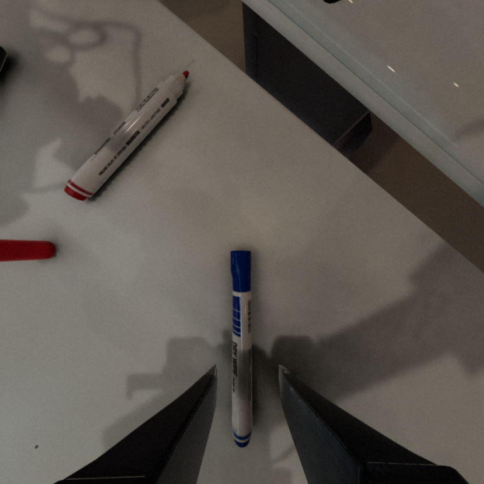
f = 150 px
In this image, how far are the gripper's fingertips from the surface at (370, 28)? Measure in cm.
=> 30.8
do i go right to grab the surface at (394, 75)?
=> yes
Tell me the sideways distance I'd have to cover to line up with the surface at (418, 11). Measure in cm.
=> right by 15.3
remaining end effector advance to the surface at (394, 75)? Measure in cm.
=> 2.3
Q: Based on the wrist camera image, which vertical direction must the end effector shift to point directly at the surface at (394, 75)?
=> up
How far ahead of your fingertips is the surface at (418, 11), counting only the way the gripper faces? Measure in cm.
=> 1.6
